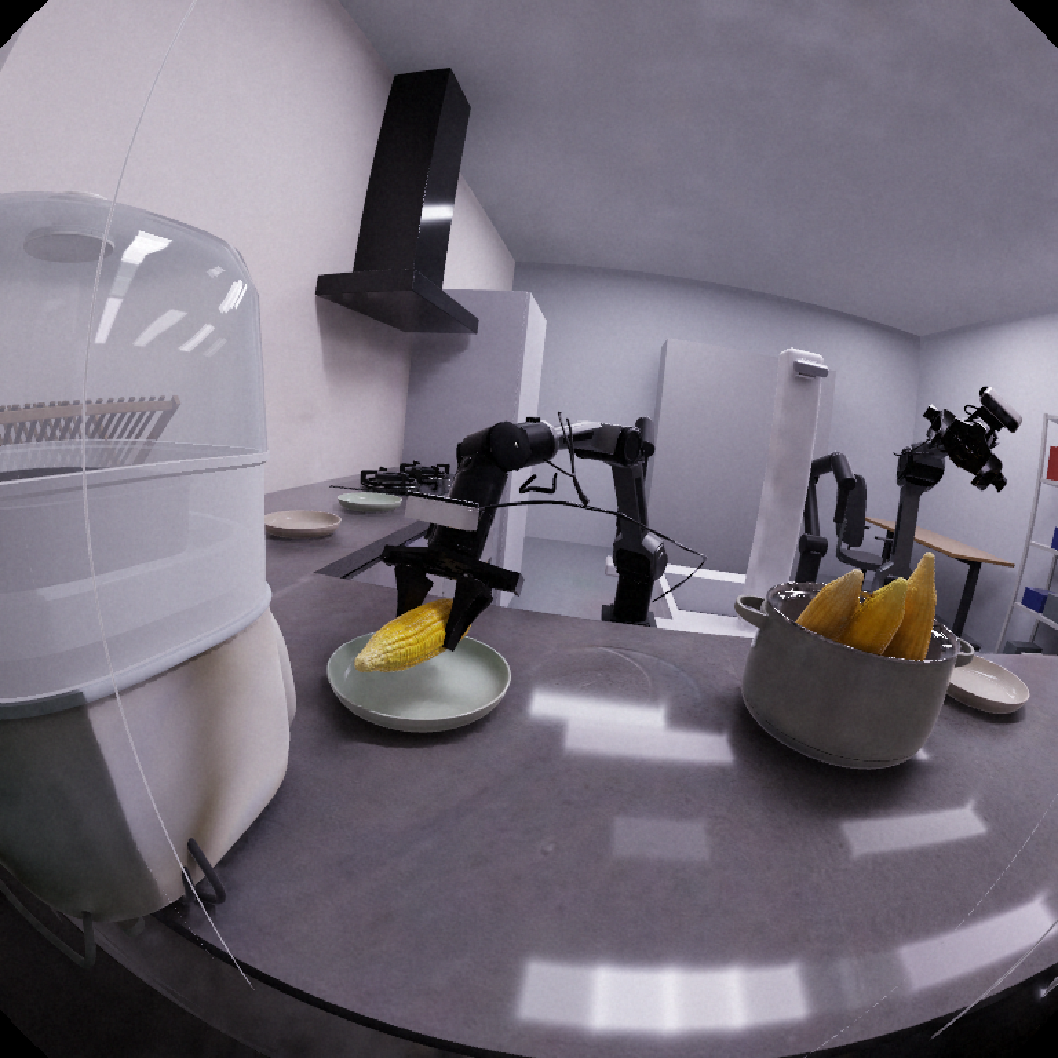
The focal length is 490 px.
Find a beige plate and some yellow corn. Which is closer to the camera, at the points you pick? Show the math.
Beige plate: at (298, 524), depth ≈ 112.8 cm
Yellow corn: at (420, 641), depth ≈ 43.5 cm
Compare the depths: 43.5 < 112.8
Answer: yellow corn
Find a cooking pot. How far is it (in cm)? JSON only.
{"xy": [821, 707], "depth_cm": 38.6}
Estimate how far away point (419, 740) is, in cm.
42.1
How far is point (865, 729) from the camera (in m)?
0.36
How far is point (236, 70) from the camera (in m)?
0.77
